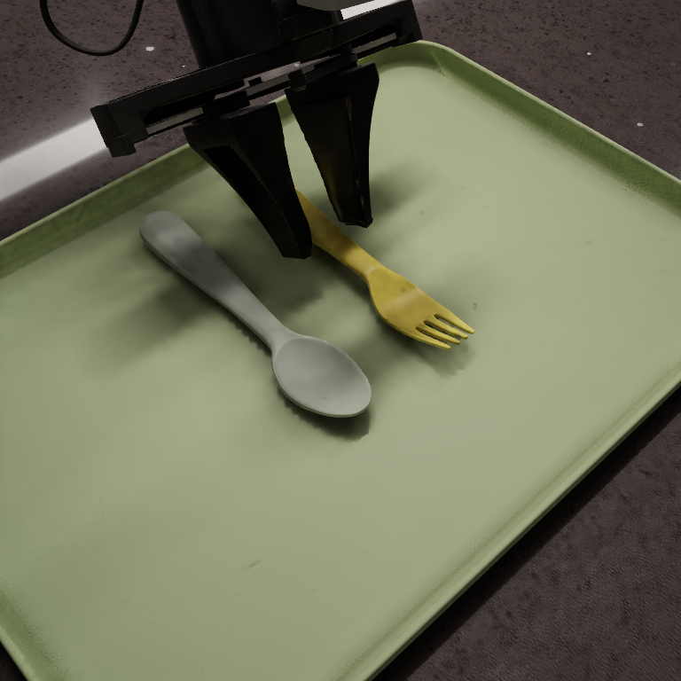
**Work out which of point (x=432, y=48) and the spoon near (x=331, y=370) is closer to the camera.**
spoon near (x=331, y=370)

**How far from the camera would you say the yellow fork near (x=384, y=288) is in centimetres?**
40.7

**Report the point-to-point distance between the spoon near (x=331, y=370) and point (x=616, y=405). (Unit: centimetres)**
12.3

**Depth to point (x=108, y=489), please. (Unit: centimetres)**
34.6

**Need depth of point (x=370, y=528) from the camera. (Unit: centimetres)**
33.8

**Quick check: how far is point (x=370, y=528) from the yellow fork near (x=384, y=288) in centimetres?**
11.9

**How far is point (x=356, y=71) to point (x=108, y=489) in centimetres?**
20.5

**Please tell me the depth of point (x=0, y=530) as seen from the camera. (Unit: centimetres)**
33.4

